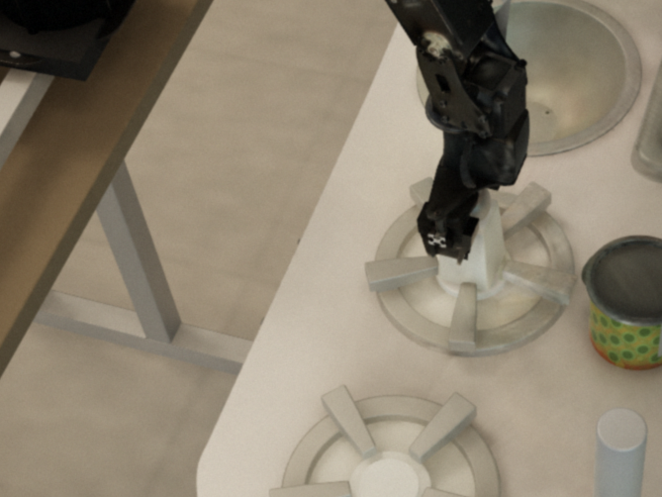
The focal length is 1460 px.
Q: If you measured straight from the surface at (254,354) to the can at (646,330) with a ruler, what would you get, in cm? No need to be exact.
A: around 25 cm
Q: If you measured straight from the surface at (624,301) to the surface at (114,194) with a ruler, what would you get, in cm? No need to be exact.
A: around 59 cm
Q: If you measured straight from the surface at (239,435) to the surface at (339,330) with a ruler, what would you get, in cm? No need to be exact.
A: around 10 cm
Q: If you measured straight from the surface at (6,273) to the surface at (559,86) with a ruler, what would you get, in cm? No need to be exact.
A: around 46 cm
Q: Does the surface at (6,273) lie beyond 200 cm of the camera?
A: nope
